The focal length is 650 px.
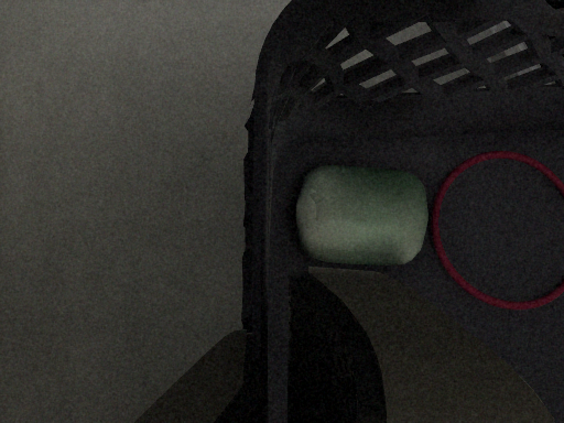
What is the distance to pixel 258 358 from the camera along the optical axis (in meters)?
0.088

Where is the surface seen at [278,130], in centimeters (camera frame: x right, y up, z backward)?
(-0.1, 1.7, -14.1)

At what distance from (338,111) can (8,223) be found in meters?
0.137

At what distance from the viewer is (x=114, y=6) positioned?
0.246m

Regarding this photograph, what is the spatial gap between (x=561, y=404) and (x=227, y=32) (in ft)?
0.570

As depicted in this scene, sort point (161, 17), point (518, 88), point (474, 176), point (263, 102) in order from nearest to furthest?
point (263, 102)
point (518, 88)
point (474, 176)
point (161, 17)

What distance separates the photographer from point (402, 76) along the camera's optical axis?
0.137 meters

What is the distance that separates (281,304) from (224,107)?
4.42 inches

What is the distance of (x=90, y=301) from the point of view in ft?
0.756

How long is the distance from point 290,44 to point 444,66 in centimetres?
4.6

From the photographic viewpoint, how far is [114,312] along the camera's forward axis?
23.1 cm

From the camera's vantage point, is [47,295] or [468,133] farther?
[47,295]

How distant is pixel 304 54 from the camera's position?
0.115 m

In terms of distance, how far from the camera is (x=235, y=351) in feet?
0.293

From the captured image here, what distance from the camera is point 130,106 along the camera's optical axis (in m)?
0.243

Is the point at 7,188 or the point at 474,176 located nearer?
the point at 474,176

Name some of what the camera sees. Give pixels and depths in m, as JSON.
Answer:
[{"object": "red rubber band", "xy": [541, 166], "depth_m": 0.175}]

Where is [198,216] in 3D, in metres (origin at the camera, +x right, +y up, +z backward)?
(-0.031, -0.002, -0.242)
